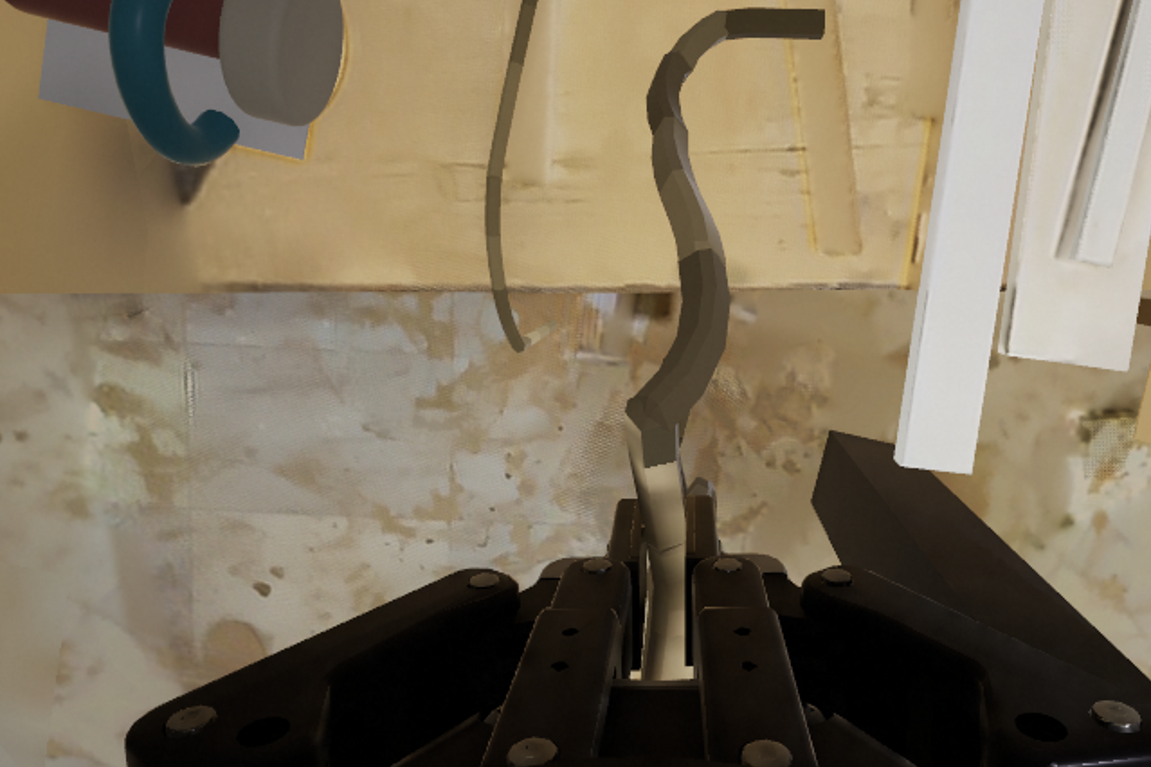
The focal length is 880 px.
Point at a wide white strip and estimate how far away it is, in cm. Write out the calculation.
Pixel: (950, 303)
Edges: (940, 147), (1019, 159)
Size in the image = √((1019 - 940)² + (159 - 147)²) = 80 px
Physical size ≈ 5.2 cm
Depth = focal length × physical size / size in the image = 880 × 5.2 / 80 = 57.2 cm
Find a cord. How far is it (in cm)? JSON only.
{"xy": [672, 398], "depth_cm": 16.0}
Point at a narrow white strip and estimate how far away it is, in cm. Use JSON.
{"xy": [1123, 164], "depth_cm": 58.6}
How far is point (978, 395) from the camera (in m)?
0.612
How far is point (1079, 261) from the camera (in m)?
0.603
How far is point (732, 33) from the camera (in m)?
0.289
